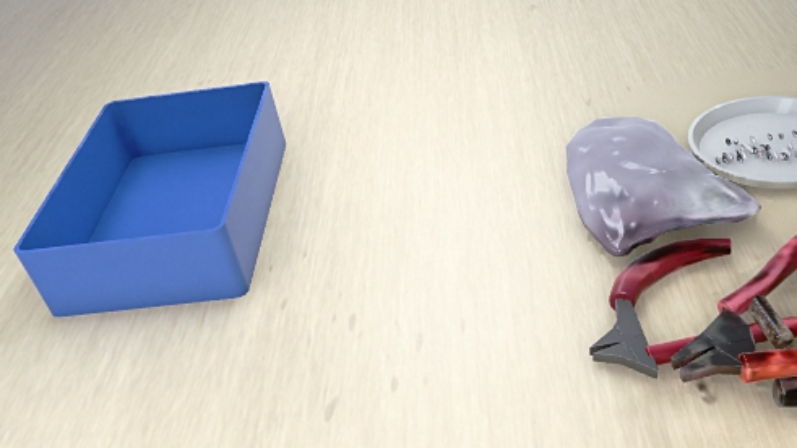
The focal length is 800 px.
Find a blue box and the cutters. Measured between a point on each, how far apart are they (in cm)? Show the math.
Blue box: pixel (163, 172), depth ≈ 67.4 cm
Cutters: pixel (721, 353), depth ≈ 41.9 cm
Gap in the image plane ≈ 40.3 cm
Depth gap = 67.4 − 41.9 = 25.5 cm
Straight-line distance = √(gap in the image plane² + depth gap²) = √(40.3² + 25.5²) = 47.7 cm
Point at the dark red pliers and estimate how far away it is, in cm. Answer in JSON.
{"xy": [635, 276], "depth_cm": 48.3}
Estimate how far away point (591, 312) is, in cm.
48.5
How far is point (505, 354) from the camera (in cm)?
46.8
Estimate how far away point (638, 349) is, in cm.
44.3
